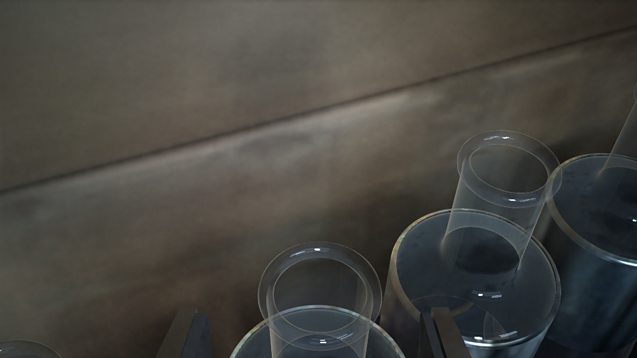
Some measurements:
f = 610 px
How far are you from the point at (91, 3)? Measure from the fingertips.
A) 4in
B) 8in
A)
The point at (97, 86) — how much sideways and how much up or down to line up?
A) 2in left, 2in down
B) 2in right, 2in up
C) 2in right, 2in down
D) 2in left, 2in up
D)
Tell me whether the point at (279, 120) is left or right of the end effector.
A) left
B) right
A)
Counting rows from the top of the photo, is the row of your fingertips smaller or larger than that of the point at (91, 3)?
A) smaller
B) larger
B)
